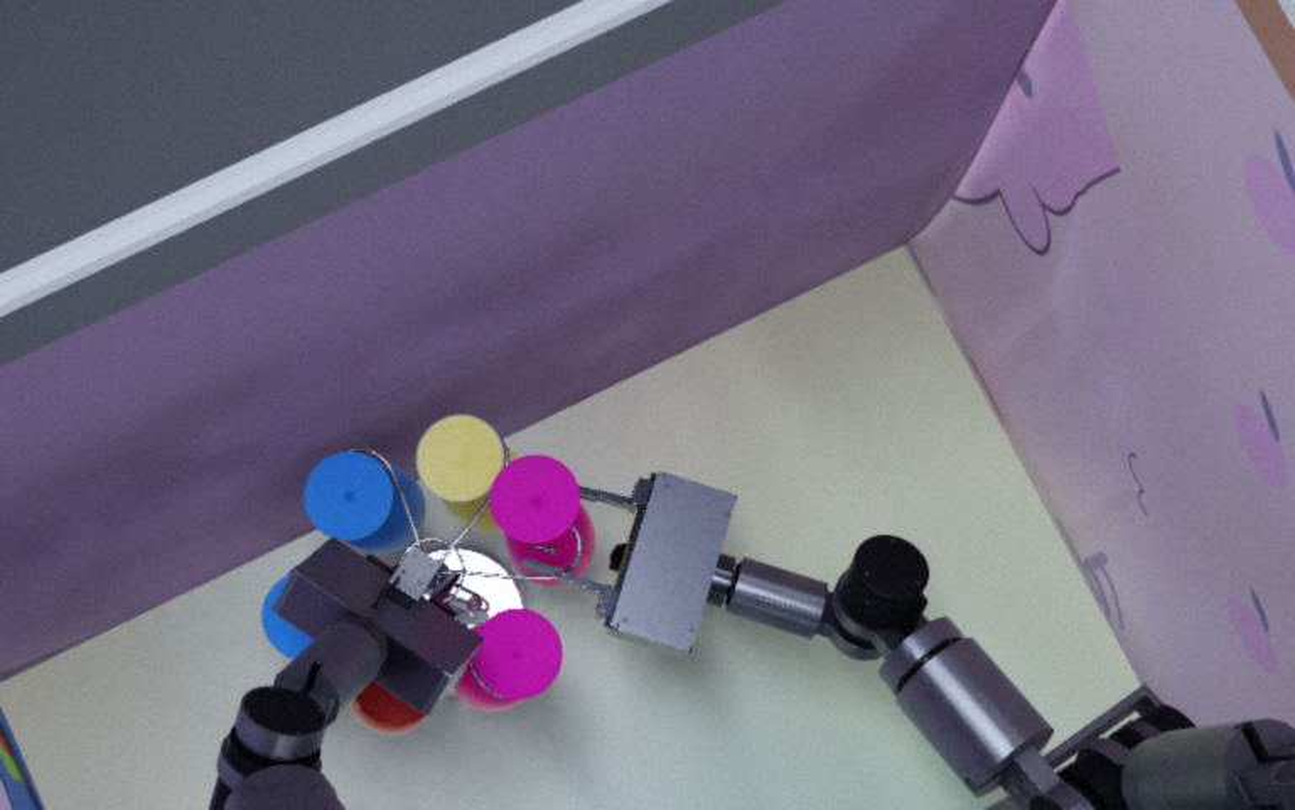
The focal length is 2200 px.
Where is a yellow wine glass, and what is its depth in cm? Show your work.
Location: (451, 442)
Edge pixels: (431, 492), (494, 430)
Size in the image = sqrt((494 - 431)^2 + (492 - 430)^2) = 88 px
Real size: about 7.4 cm
Distance from the camera = focal length * real size / size in the image = 2200 * 7.4 / 88 = 185.0 cm
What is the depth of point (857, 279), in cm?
225.0
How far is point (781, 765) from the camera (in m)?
2.144
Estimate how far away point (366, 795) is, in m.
2.119
